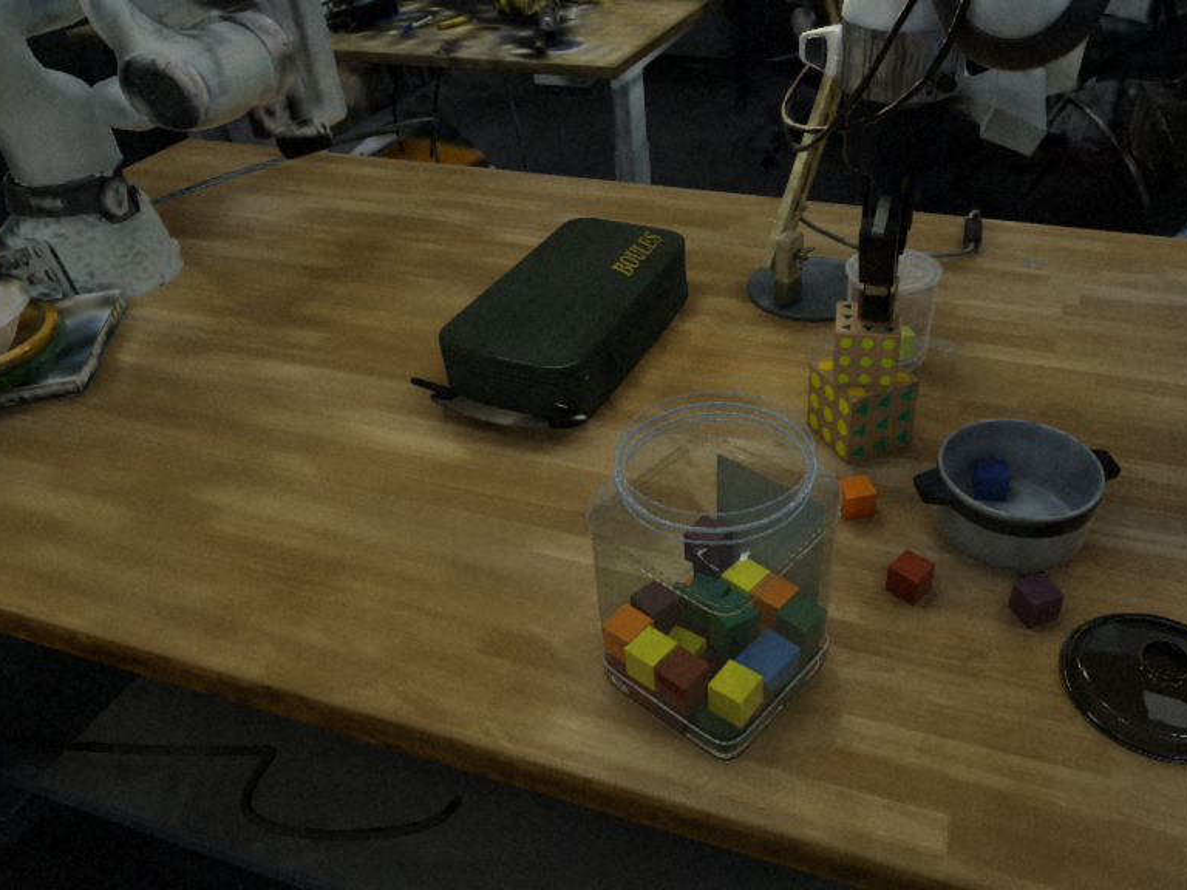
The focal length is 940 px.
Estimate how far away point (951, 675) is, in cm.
64.9
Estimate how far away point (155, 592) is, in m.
0.738
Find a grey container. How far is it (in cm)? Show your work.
Position in the image: (1048, 536)
Edges: (938, 452), (1088, 530)
Apparent size = √((1088 − 938)² + (530 − 452)²) = 169 px
Real size ≈ 12.4 cm
Depth = focal length × real size ÷ apparent size = 940 × 12.4 ÷ 169 = 69.0 cm
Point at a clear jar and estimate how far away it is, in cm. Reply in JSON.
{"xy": [725, 631], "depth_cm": 52.6}
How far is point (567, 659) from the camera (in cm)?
67.2
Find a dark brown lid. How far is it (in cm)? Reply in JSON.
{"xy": [1166, 662], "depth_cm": 61.2}
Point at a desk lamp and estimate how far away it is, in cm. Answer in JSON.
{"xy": [826, 285], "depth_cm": 107.7}
